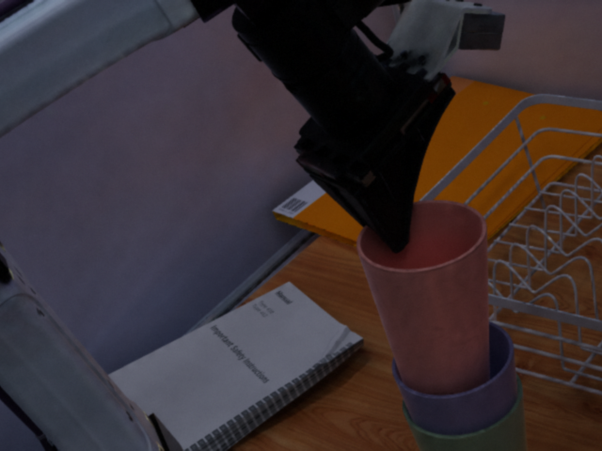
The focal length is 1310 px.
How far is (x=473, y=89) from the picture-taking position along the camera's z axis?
157.6cm

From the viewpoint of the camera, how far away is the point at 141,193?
1328 mm

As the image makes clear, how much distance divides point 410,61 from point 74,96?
1.543 feet

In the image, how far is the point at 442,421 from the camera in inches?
35.77

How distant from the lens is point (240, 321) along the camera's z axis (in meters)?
1.304

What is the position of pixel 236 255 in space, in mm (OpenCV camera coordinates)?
(-71, 33, 1453)

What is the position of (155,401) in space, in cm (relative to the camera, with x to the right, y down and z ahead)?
(-13.6, 16.5, 122.7)

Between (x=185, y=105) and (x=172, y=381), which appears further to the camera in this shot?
(x=185, y=105)

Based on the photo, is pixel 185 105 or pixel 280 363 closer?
pixel 280 363

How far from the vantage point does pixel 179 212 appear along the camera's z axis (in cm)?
137.4

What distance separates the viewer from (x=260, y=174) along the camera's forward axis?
1458mm

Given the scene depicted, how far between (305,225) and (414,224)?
530 mm

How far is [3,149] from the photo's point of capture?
1.190m

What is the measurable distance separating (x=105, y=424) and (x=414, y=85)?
11.92 inches

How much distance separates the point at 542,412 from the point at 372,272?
0.313m

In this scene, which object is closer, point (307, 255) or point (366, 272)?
point (366, 272)

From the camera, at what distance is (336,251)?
4.546 feet
